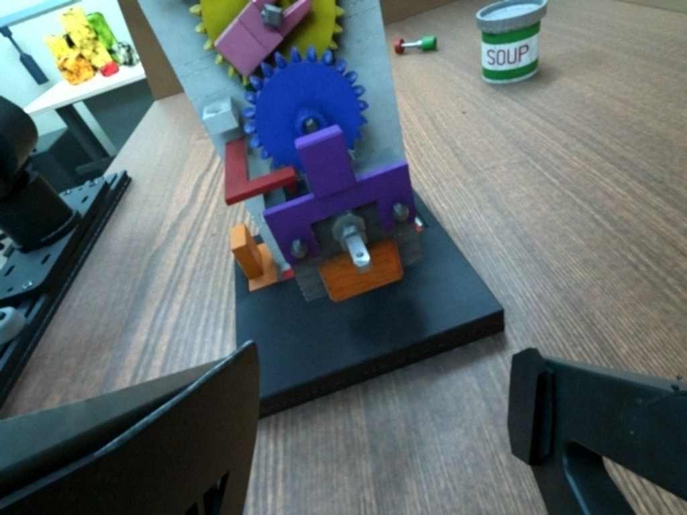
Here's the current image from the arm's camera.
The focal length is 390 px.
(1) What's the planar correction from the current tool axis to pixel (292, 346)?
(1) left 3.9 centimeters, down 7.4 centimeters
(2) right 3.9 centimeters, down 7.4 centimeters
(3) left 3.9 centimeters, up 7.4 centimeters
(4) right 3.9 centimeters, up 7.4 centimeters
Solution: 1
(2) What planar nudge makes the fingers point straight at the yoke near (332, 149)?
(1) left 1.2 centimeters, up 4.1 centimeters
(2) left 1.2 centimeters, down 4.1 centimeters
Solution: 1
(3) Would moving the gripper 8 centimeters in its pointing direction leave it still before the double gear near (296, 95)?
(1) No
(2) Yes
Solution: 2
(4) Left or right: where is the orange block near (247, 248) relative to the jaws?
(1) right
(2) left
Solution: 2
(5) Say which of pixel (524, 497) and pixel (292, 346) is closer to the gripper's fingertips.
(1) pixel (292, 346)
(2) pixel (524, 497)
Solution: 2
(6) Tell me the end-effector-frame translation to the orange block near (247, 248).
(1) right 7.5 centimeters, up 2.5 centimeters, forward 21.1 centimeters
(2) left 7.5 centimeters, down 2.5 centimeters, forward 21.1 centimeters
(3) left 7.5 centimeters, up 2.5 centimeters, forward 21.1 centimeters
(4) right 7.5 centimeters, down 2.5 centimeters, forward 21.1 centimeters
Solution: 2
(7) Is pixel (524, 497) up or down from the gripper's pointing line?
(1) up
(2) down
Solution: 2
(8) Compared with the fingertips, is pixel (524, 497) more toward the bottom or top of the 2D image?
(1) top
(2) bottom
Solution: 2
